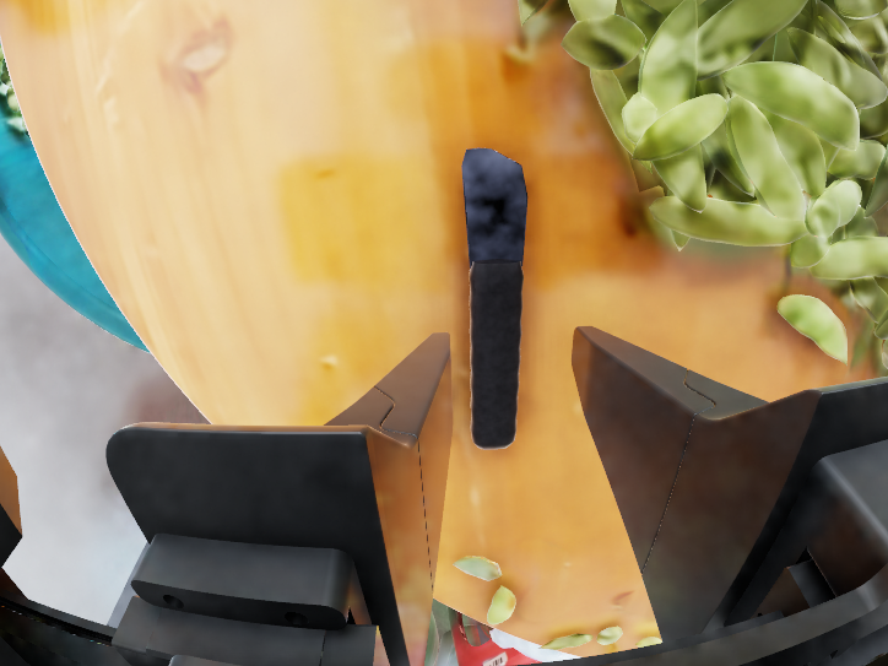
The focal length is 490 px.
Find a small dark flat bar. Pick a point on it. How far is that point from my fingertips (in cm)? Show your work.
Where the fingertips would meet: at (512, 351), depth ≈ 11.4 cm
Small dark flat bar: at (497, 201), depth ≈ 11.5 cm
Ahead = object depth - fingertip depth = 11.5 - 11.4 = 0.1 cm
Right of the fingertips ≈ -0.3 cm
Down from the fingertips ≈ -3.6 cm
Distance = √(ahead² + right² + down²) = √(0.1² + (-0.3)² + (-3.6)²) = 3.6 cm
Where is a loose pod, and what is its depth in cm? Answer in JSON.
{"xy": [810, 320], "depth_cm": 12.6}
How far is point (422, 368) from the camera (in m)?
0.087
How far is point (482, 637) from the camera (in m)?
1.462
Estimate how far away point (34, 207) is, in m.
0.193
